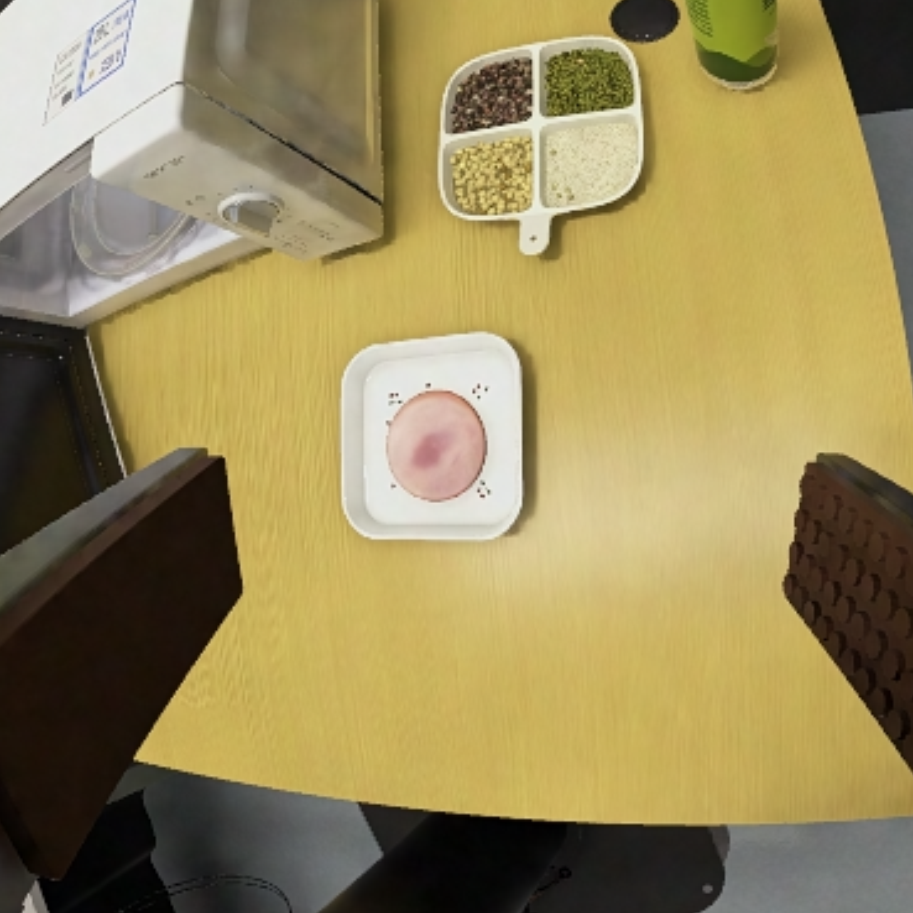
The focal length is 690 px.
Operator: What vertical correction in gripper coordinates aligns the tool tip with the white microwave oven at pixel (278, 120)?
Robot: 14.1 cm up
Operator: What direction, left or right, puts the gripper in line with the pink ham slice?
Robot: left
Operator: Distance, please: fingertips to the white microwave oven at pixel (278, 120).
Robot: 41.6 cm
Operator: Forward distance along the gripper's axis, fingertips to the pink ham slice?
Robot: 40.8 cm
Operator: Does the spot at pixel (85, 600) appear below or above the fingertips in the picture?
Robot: below
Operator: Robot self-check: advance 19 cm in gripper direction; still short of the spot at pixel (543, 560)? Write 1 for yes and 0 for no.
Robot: 1
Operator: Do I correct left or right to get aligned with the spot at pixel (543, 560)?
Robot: right
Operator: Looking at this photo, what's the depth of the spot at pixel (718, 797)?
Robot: 47.0 cm
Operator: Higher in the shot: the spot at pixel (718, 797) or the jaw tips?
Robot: the jaw tips
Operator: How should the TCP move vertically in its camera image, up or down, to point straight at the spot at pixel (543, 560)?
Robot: down
